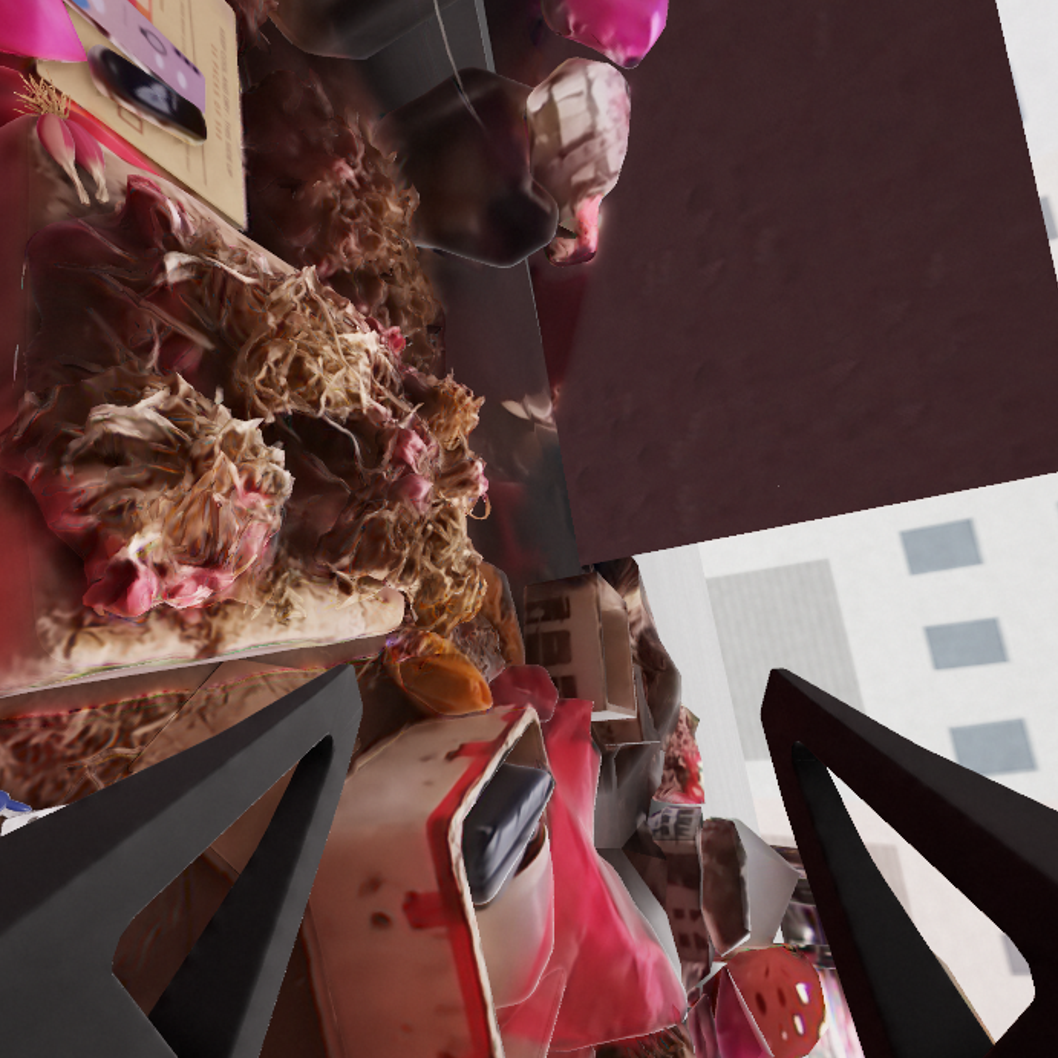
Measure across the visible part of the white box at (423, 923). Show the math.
Real size ≈ 36.9 cm
Opposite edges: (315, 930), (554, 915)
Size in pixels = √((554 − 315)² + (930 − 915)²) = 239 px
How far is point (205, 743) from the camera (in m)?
0.08
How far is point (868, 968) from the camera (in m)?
0.08
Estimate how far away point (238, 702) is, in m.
0.74
